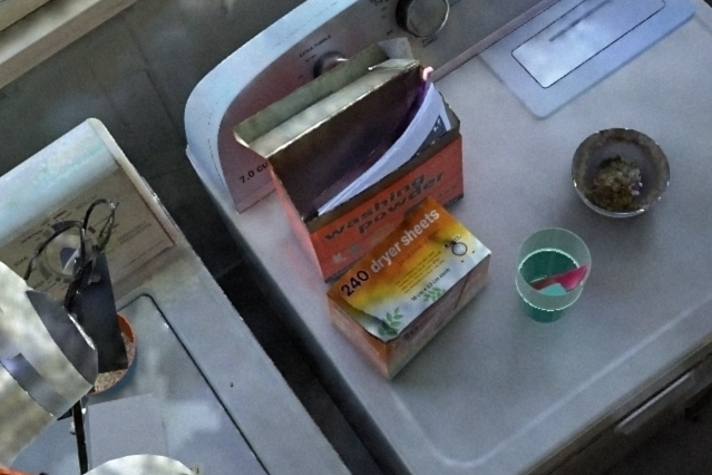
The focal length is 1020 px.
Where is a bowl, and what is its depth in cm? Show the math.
Pixel: (650, 160)
Edge pixels: (571, 172), (669, 172)
Apparent size = 669 - 571 = 98 px
Real size ≈ 12.2 cm
Depth = focal length · real size / apparent size = 1020 · 12.2 / 98 = 127.0 cm
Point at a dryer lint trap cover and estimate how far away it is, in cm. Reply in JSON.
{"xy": [575, 36], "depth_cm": 147.3}
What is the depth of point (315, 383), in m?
2.262
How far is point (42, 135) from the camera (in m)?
1.597
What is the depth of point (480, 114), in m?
1.450
